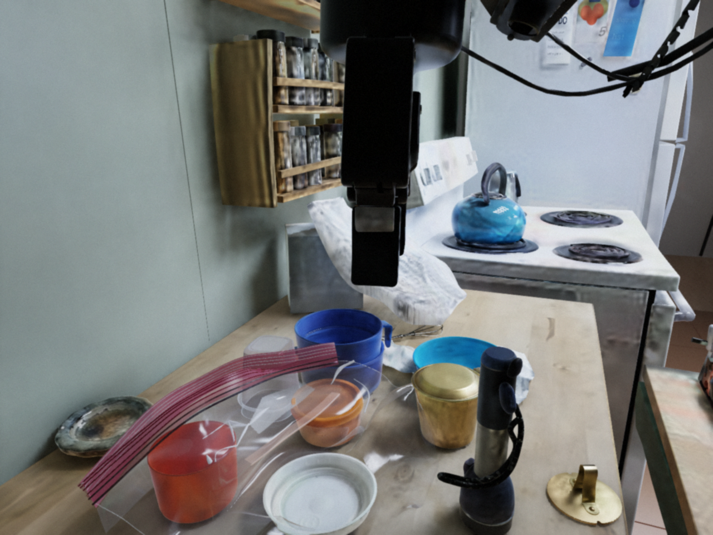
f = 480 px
Query: between the pocket torch at (487, 514) and the orange container at (336, 422) which is further from camera
Result: the orange container
Query: Identify whichever of the small white plastic lid at (344, 482) and the point at (655, 330) lies farther from the camera.
Result: the point at (655, 330)
Query: Which object lies further away from the lens, the point at (535, 57) or the gold lid at (573, 502)?
Result: the point at (535, 57)
